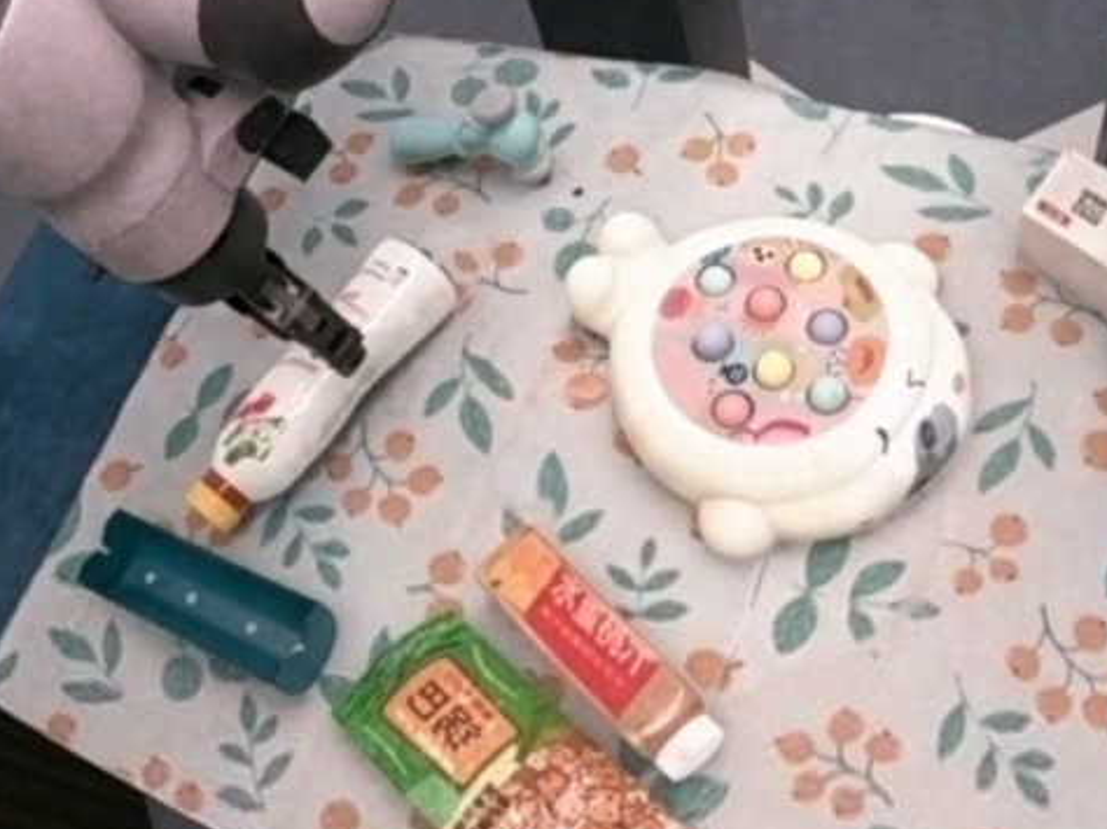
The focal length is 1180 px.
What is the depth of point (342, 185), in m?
0.886
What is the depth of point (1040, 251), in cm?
67.9
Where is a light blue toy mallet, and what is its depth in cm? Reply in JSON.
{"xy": [430, 143], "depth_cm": 84.2}
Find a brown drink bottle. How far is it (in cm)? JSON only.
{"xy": [634, 706], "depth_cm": 59.4}
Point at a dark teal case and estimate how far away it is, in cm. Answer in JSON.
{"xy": [127, 533], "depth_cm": 75.8}
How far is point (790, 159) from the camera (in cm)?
79.1
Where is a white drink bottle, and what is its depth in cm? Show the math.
Pixel: (302, 384)
Endpoints: (216, 494), (431, 260)
Apparent size = sqrt((431 - 216)^2 + (494 - 260)^2) = 318 px
True size: about 20.3 cm
Distance = focal length * true size / apparent size = 1180 * 20.3 / 318 = 75.3 cm
